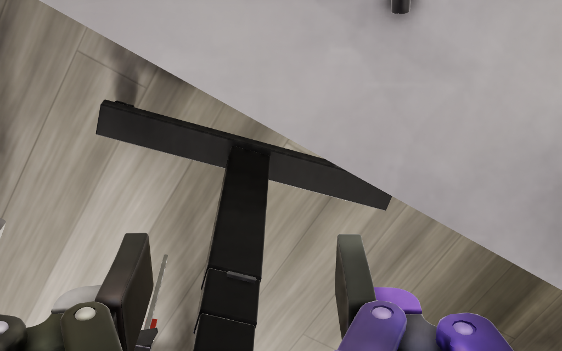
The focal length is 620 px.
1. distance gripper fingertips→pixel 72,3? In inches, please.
approx. 7.6 in
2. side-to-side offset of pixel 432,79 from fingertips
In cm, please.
right by 9.3 cm
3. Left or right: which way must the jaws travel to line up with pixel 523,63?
right
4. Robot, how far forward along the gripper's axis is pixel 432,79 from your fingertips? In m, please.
approx. 0.155 m
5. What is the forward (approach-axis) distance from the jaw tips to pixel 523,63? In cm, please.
approx. 15.4 cm
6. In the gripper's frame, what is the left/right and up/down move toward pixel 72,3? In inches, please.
left by 3.8 in and up by 2.2 in
